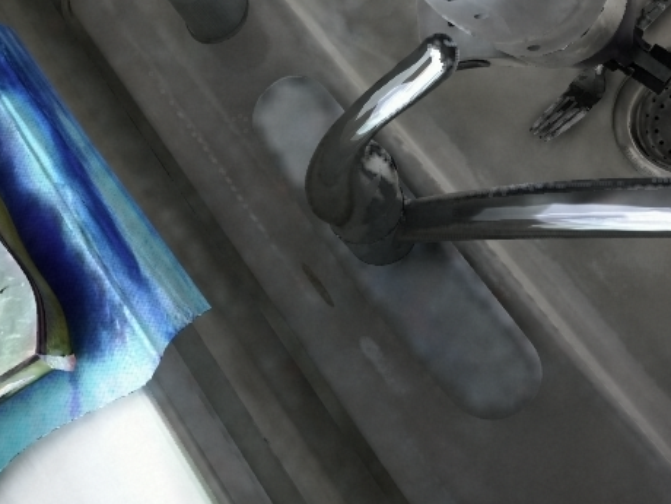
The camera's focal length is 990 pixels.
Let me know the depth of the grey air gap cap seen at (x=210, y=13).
The depth of the grey air gap cap seen at (x=210, y=13) is 637 millimeters.
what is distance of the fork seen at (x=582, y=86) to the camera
Measured from the camera, the fork seen at (x=582, y=86) is 796 millimeters away.
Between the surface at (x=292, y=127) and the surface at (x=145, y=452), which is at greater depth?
Of the pair the surface at (x=292, y=127) and the surface at (x=145, y=452), the one farther out is the surface at (x=292, y=127).
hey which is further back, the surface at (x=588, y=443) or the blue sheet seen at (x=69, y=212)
In this photo, of the surface at (x=588, y=443) and the blue sheet seen at (x=69, y=212), the more distant one is the surface at (x=588, y=443).
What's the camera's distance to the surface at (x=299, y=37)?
Looking through the camera, the surface at (x=299, y=37) is about 655 millimeters away.
